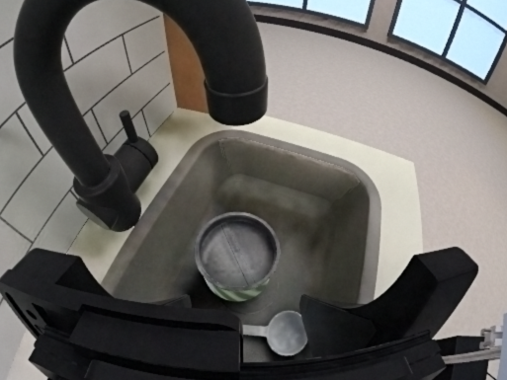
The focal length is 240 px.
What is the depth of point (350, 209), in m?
0.217
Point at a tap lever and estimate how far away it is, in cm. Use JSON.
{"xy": [142, 145], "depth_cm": 16.8}
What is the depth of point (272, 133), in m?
0.240
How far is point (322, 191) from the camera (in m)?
0.249
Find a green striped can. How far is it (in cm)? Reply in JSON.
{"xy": [227, 267], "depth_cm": 17.7}
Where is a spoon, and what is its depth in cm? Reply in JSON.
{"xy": [290, 324], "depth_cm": 18.6}
